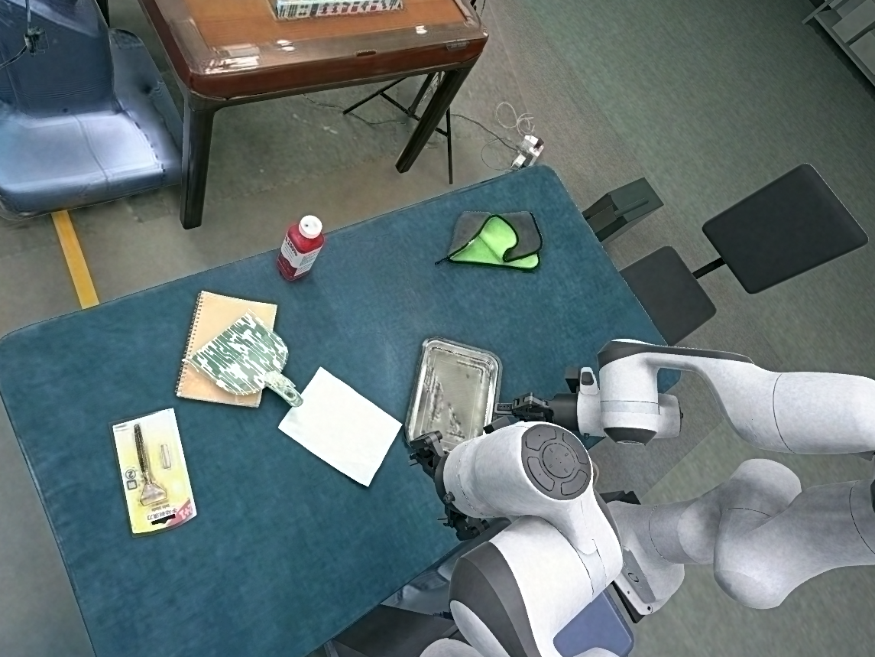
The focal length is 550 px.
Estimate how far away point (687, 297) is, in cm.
207.6
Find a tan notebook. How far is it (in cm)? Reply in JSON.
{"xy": [212, 305], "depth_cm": 108.2}
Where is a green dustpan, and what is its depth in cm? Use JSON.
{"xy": [244, 367], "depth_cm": 102.8}
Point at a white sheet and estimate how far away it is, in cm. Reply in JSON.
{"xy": [336, 430], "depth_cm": 108.2}
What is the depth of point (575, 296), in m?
1.466
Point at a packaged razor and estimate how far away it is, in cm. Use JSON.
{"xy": [145, 499], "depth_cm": 90.8}
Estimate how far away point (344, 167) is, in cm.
231.3
